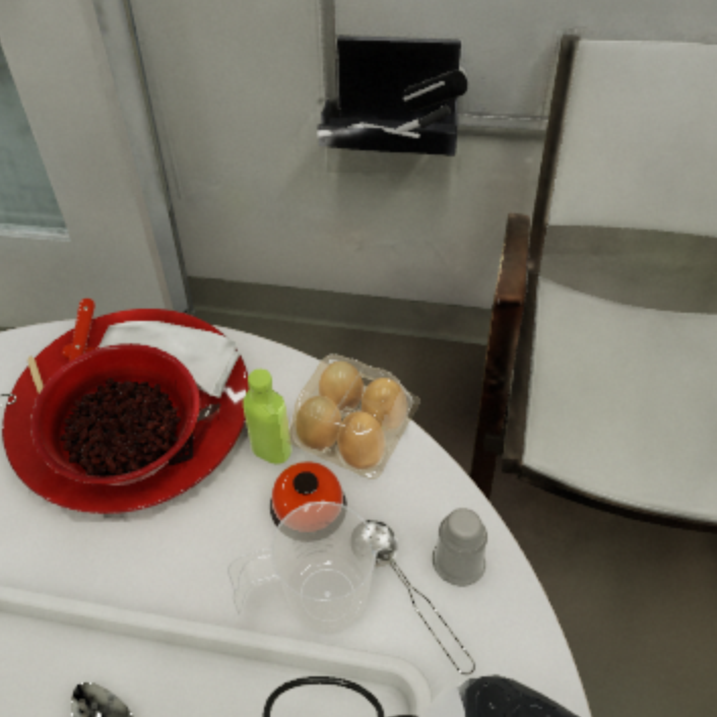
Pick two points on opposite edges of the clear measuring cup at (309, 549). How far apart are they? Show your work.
Actual size: about 9.1 cm
Edges: (296, 615), (319, 502)
Apparent size = sqrt((319 - 296)^2 + (615 - 502)^2) = 115 px
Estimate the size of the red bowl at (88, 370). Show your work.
Actual size: about 16.5 cm
Edges: (30, 414), (199, 414)
Apparent size = 199 - 30 = 169 px
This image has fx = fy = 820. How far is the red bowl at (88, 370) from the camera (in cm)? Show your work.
Depth = focal length * actual size / apparent size = 820 * 16.5 / 169 = 80.1 cm
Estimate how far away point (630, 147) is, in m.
1.281
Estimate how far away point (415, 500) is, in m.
0.761
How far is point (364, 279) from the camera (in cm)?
178.2
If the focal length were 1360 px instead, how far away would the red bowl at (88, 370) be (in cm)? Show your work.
Depth = focal length * actual size / apparent size = 1360 * 16.5 / 169 = 132.8 cm
